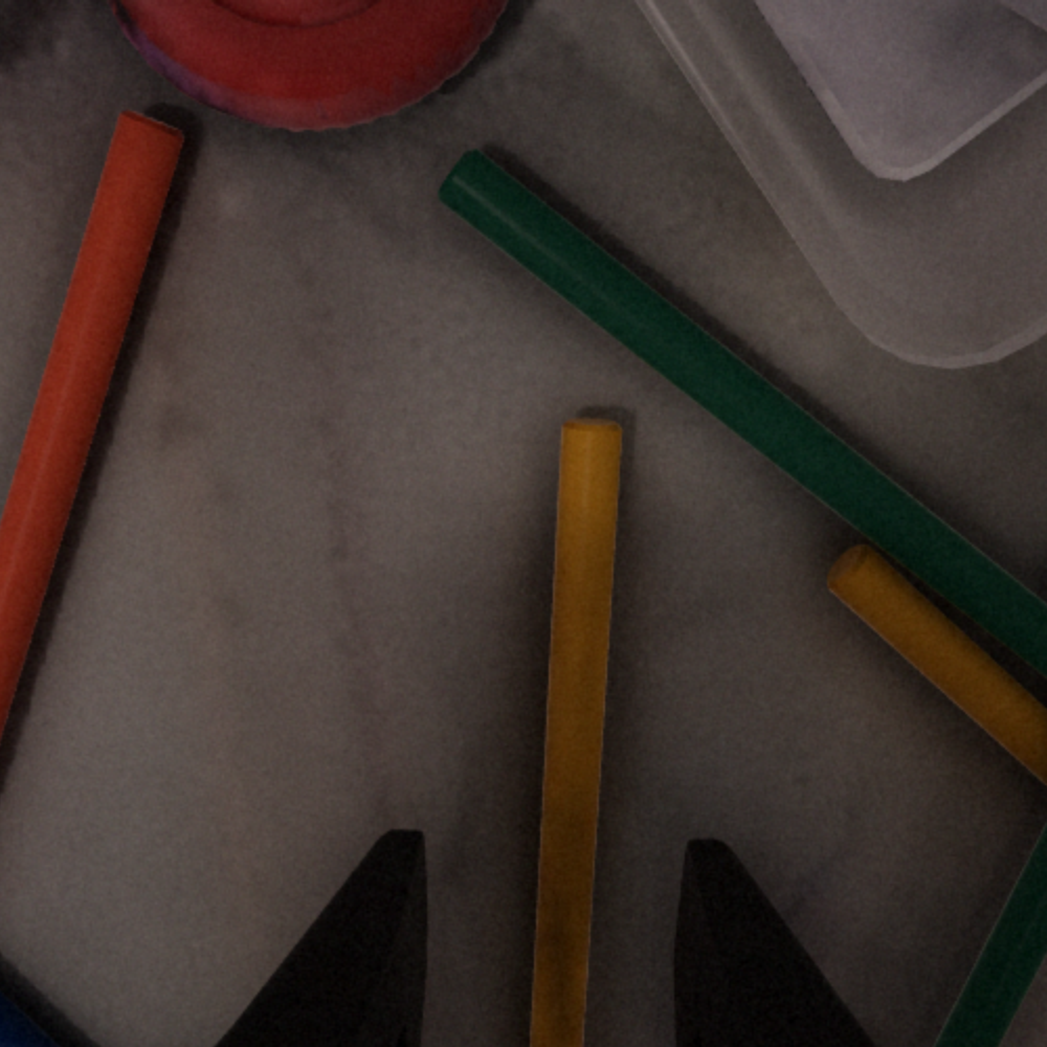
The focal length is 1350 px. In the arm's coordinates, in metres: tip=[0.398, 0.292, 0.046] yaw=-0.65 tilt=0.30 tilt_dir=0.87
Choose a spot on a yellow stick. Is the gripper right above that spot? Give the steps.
Yellow stick: at (591, 587)
Where the gripper would land: (552, 855)
Offset right in the picture ≈ 0.002 m
Offset up in the picture ≈ 0.023 m
Picture right, in the arm's axes = (cos(yaw), sin(yaw)) = (cos(-0.65), sin(-0.65)) = (0.796, -0.605)
Picture up, in the arm's axes = (-sin(yaw), cos(yaw)) = (0.605, 0.796)
Move = offset right * picture right + offset up * picture up = 0.002 * (0.796, -0.605) + 0.023 * (0.605, 0.796) = (0.016, 0.017) m
Target = tip + move = (0.398, 0.292) + (0.016, 0.017) = (0.414, 0.309) m
Distance to move = sqrt(0.016^2 + 0.017^2) = 0.023 m
Lined up (within 0.02 m)? 0.023 >= 0.02, so no
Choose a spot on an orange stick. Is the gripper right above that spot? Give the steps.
Orange stick: at (11, 612)
Where the gripper would land: (552, 855)
Offset right in the picture ≈ -0.044 m
Offset up in the picture ≈ 0.020 m
Picture right, in the arm's axes = (cos(yaw), sin(yaw)) = (cos(-0.65), sin(-0.65)) = (0.796, -0.605)
Picture up, in the arm's axes = (-sin(yaw), cos(yaw)) = (0.605, 0.796)
Move = offset right * picture right + offset up * picture up = -0.044 * (0.796, -0.605) + 0.020 * (0.605, 0.796) = (-0.023, 0.043) m
Target = tip + move = (0.398, 0.292) + (-0.023, 0.043) = (0.375, 0.335) m
Distance to move = sqrt((-0.023)^2 + 0.043^2) = 0.049 m
Lined up (within 0.02 m)? 0.049 >= 0.02, so no
